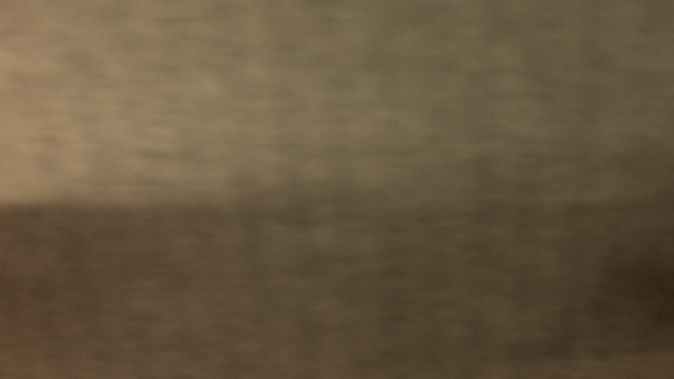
In this image, the depth of the surface at (603, 191) is roughly 12 centimeters.
In camera coordinates, the surface at (666, 110) has a depth of 11 centimeters.
The estimated depth of the surface at (106, 170) from the camera is 12 centimeters.
The distance between the lens and the surface at (64, 164) is 12 centimeters.
The distance from the camera to the surface at (454, 276) comes out to 13 centimeters.
The depth at the surface at (438, 19) is 10 centimeters.
The surface at (135, 84) has a depth from the camera of 11 centimeters.
The direct distance between the surface at (603, 191) and the surface at (438, 19) works out to 3 centimeters.
